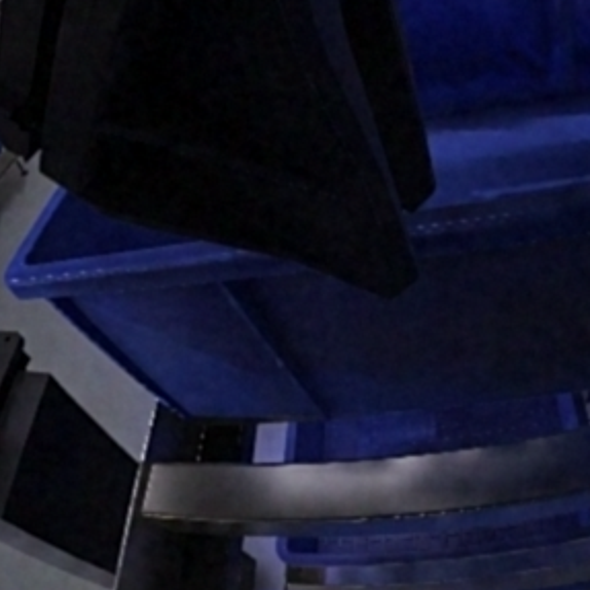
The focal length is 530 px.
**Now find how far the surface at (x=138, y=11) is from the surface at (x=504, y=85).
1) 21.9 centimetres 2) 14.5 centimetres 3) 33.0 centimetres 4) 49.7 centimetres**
4

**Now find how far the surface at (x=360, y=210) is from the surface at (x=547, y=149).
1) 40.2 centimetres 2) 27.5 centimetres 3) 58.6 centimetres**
1

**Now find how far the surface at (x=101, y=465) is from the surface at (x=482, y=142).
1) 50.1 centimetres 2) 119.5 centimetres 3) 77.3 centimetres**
1

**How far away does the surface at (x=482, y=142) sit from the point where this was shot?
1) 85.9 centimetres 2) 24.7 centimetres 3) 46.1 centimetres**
3

